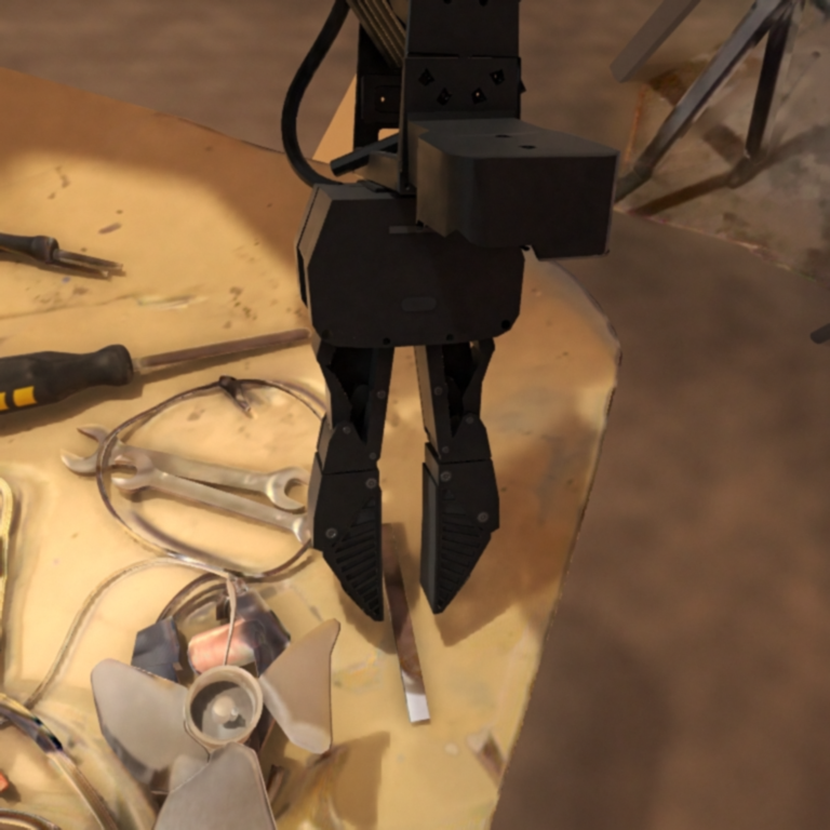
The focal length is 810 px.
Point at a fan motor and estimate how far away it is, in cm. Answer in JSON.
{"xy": [202, 785], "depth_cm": 28.3}
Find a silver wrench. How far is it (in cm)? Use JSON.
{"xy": [214, 496], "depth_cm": 40.0}
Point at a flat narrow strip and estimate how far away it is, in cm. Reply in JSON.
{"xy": [401, 627], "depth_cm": 38.4}
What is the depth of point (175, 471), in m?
0.406
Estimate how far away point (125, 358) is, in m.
0.415
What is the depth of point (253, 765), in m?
0.274
